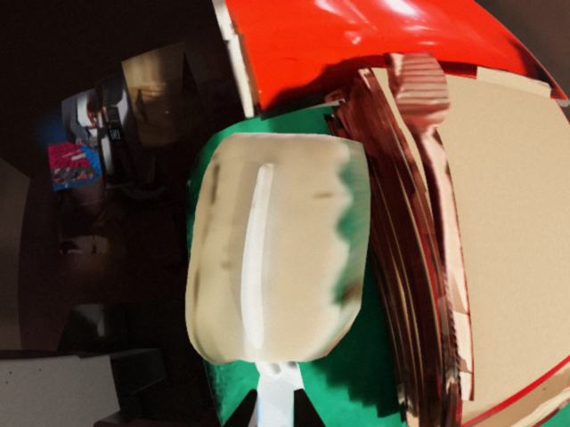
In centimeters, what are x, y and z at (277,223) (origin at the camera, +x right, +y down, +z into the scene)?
(-0.2, 0.3, 8.6)

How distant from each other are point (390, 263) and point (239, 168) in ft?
0.359

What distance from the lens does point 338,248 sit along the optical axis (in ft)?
0.281

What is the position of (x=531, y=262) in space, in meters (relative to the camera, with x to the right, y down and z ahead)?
(0.148, 0.030, 0.108)

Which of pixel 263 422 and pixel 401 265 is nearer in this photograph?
pixel 263 422

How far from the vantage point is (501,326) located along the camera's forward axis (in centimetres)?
9.7

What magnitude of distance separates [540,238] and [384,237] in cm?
11.1

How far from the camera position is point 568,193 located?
0.405 feet

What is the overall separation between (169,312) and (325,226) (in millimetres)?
982

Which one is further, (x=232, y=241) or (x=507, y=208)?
(x=507, y=208)

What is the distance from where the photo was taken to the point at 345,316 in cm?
8.6

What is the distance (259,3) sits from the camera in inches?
9.83

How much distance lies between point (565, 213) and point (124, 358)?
3.084 feet

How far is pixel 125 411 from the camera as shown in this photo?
637 millimetres

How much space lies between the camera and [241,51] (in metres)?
0.210

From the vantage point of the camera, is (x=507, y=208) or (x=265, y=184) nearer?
(x=265, y=184)

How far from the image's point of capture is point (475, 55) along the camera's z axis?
22.2 centimetres
